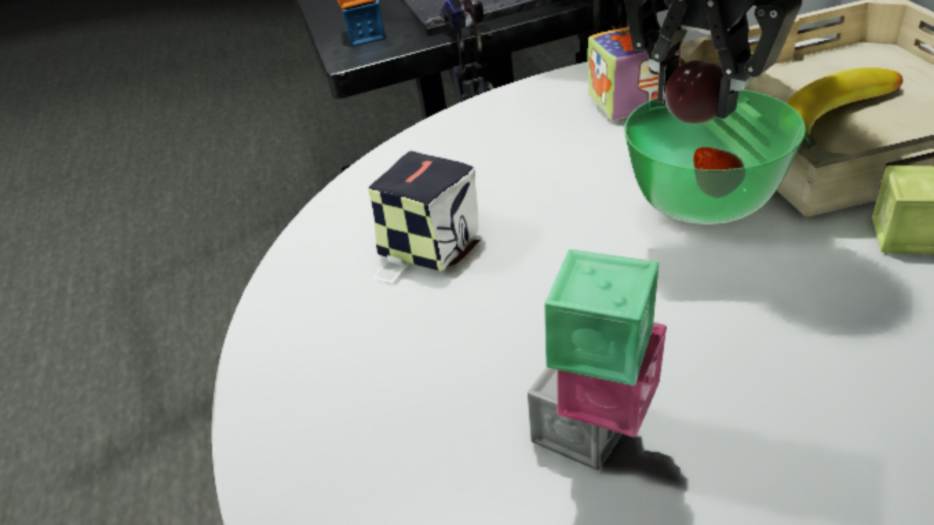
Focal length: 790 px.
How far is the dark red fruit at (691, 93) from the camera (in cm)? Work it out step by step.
True size ≈ 5.1 cm
Edges: (686, 122), (698, 60)
Size in pixels = √((698 − 686)² + (122 − 60)²) = 63 px
Depth = focal length × true size / size in pixels = 790 × 5.1 / 63 = 64.0 cm
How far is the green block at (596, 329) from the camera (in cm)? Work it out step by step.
True size ≈ 7.3 cm
Edges: (590, 376), (607, 254)
Size in pixels = √((607 − 590)² + (376 − 254)²) = 123 px
Depth = focal length × true size / size in pixels = 790 × 7.3 / 123 = 46.9 cm
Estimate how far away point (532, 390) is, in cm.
54.3
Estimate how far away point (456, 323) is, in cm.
68.9
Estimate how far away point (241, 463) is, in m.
0.605
